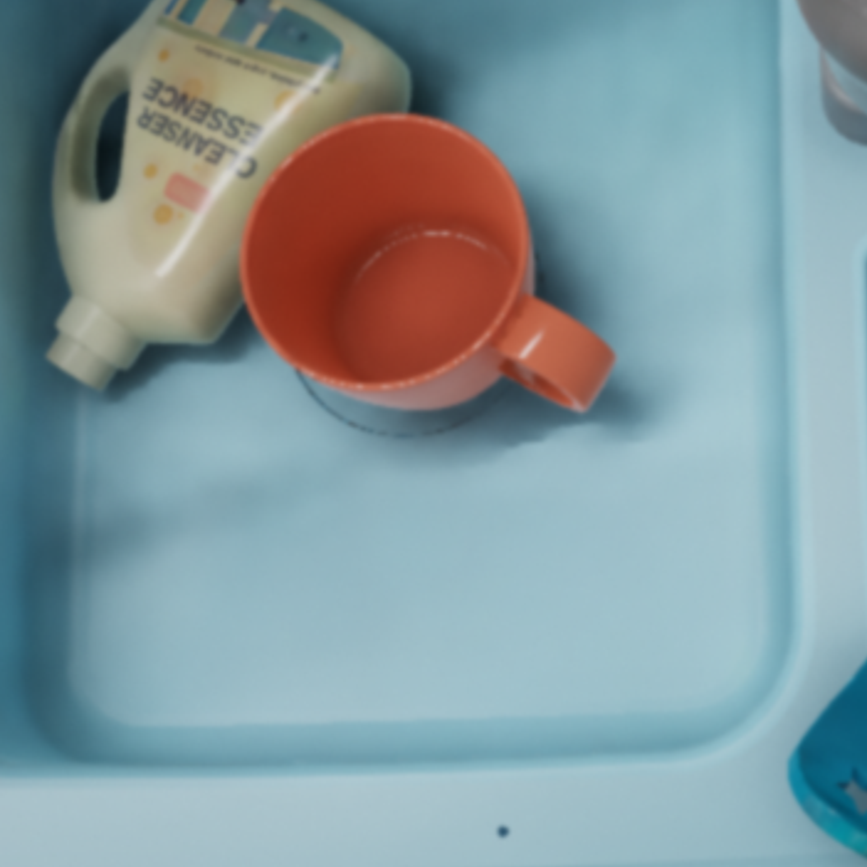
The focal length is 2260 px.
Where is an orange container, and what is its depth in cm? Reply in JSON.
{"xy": [366, 287], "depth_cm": 48.3}
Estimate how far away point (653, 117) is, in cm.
48.6
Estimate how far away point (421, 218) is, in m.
0.484
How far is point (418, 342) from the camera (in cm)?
47.8
